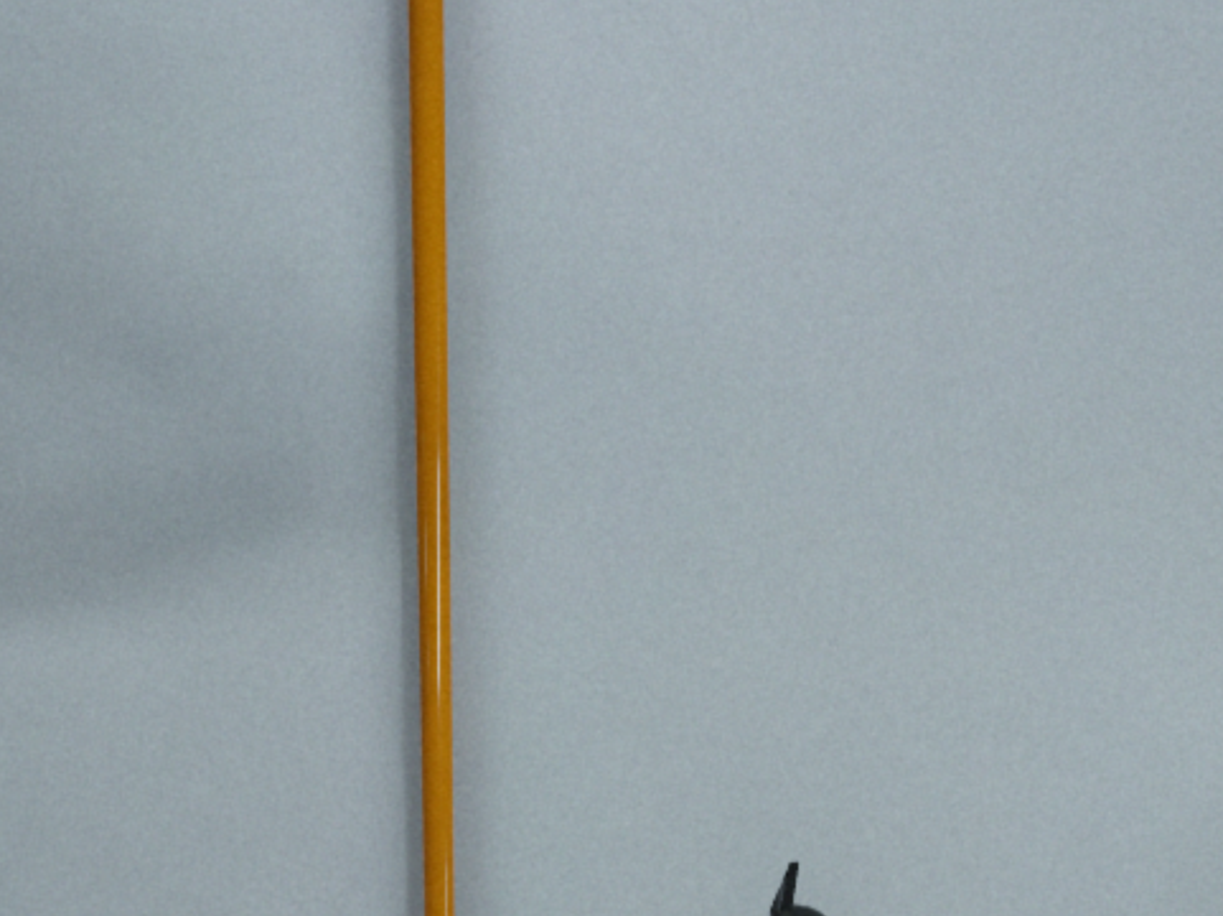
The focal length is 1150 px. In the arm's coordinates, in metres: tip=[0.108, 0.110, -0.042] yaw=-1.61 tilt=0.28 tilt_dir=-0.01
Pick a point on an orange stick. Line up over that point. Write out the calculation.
Orange stick: pixel (433, 97)
Where the gripper would land: (508, 670)
Gap right in the image: about -0.007 m
Gap up in the image: about 0.073 m
Image right, in the arm's axes = (cos(yaw), sin(yaw)) = (cos(-1.61), sin(-1.61)) = (-0.039, -0.999)
Image up, in the arm's axes = (-sin(yaw), cos(yaw)) = (0.999, -0.039)
Move = gap right * image right + gap up * image up = -0.007 * (-0.039, -0.999) + 0.073 * (0.999, -0.039) = (0.073, 0.004) m
Target = tip + move = (0.108, 0.110) + (0.073, 0.004) = (0.181, 0.114) m
Distance to move = sqrt(0.073^2 + 0.004^2) = 0.073 m
Lined up before the move (within 0.02 m)? 0.073 >= 0.02, so no
